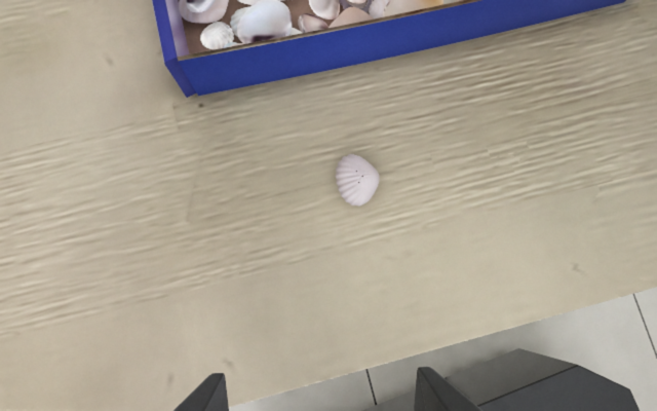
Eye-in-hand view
- How much jaw opening does the small pink seashell require, in millimeters?
- Roughly 26 mm
- please estimate depth for the white cockle near (211, 37)
I need it in millimeters.
- Roughly 253 mm
